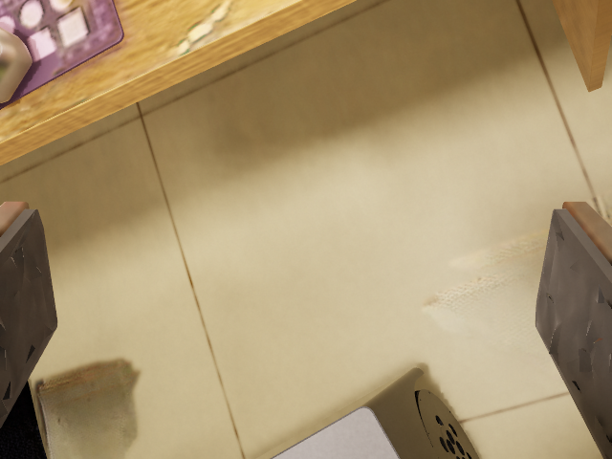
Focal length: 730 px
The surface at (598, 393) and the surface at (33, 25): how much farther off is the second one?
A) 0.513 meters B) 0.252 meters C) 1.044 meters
B

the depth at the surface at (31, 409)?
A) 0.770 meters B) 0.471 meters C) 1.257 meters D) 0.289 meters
C

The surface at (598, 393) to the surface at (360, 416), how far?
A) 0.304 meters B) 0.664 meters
B

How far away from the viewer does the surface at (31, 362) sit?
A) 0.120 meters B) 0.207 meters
A

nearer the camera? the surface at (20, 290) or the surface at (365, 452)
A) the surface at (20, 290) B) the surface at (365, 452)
A

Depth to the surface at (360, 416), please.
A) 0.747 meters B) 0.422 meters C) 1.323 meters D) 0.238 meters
A

